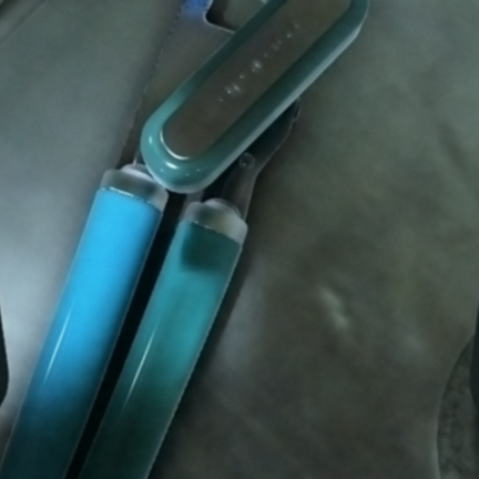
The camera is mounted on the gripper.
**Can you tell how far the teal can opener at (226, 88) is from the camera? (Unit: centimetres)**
21.8

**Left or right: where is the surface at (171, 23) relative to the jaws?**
left

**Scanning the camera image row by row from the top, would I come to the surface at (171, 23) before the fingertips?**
yes

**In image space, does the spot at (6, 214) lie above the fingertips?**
yes

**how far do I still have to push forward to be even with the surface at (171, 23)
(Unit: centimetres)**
15.5

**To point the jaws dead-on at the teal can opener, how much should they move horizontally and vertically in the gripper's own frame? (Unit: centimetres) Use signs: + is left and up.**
0.5, 2.6

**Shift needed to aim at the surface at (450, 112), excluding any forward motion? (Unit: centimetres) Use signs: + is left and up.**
-7.6, 0.8

